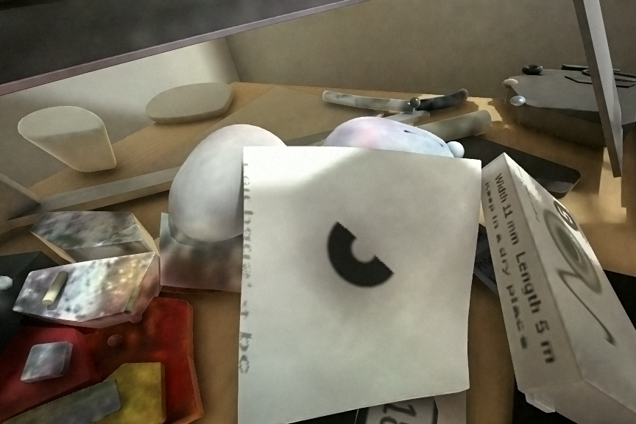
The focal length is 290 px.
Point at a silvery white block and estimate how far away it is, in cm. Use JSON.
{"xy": [52, 301], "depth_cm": 10.8}
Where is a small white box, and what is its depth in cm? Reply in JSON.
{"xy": [556, 371], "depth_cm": 6.0}
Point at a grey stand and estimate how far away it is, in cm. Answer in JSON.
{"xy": [574, 93], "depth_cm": 21.5}
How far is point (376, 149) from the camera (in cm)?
12.0
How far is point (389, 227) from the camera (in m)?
0.101
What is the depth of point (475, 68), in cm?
35.5
